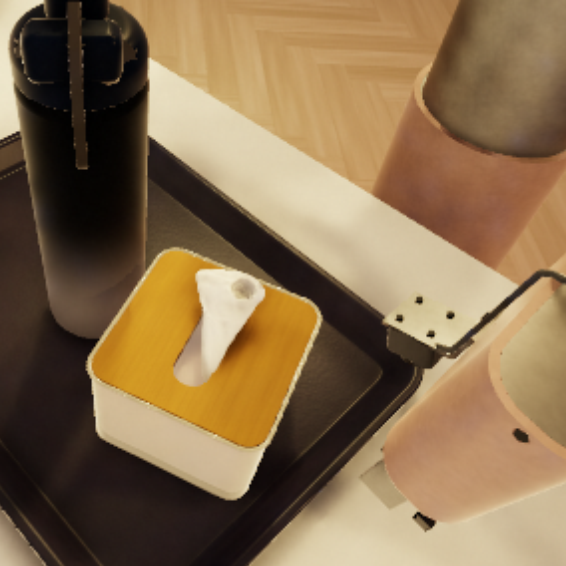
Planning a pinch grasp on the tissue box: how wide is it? 4.6 in.
